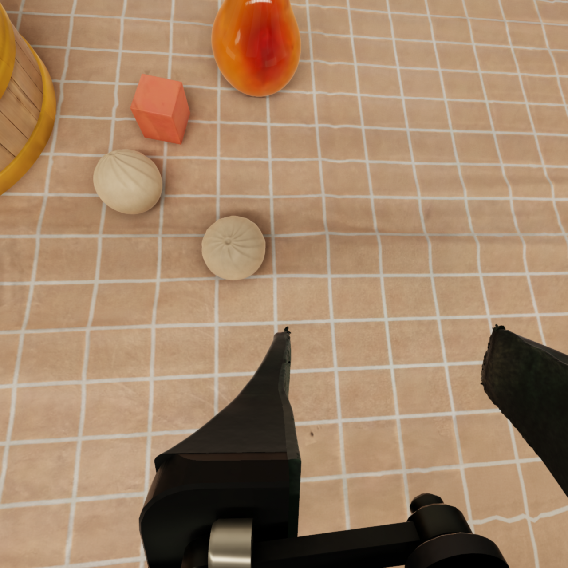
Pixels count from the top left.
Measured in 3D, the distance from the bun seen at x=232, y=254 to the spot at pixel x=528, y=427 is 193 millimeters.
The bun seen at x=232, y=254 appears at a camera distance of 242 millimeters.
The coral cube seen at x=163, y=98 has a depth from the camera of 269 millimeters.
Measured from the camera, the farther of the spot at pixel x=528, y=427 and the spot at pixel x=10, y=223 is the spot at pixel x=10, y=223.
The depth at the orange pear seen at x=249, y=30 is 257 millimeters.
The depth at the spot at pixel x=529, y=450 is 262 millimeters.
Depth-wise, of the spot at pixel x=424, y=330 and the spot at pixel x=39, y=393, the nearer is the spot at pixel x=39, y=393.
